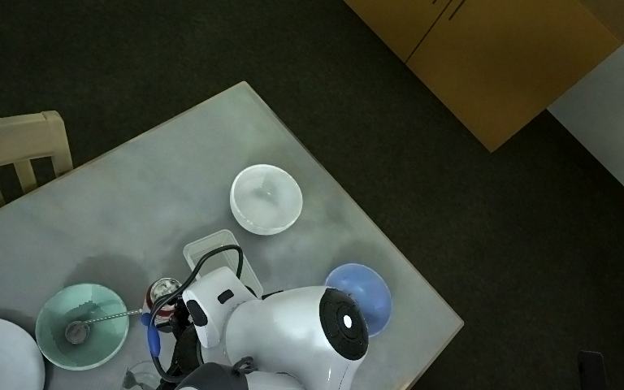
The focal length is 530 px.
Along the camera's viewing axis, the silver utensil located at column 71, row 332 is 88.4 centimeters out.
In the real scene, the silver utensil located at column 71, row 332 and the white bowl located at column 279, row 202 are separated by 46.9 centimeters, point to point.
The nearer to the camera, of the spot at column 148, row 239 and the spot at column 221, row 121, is the spot at column 148, row 239.
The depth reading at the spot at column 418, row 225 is 220.0 centimeters.
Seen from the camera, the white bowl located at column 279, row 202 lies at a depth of 113.4 centimeters.
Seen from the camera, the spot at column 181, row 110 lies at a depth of 206.4 centimeters.
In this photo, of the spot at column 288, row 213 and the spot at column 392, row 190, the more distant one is the spot at column 392, row 190.
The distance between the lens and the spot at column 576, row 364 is 215.3 centimeters.
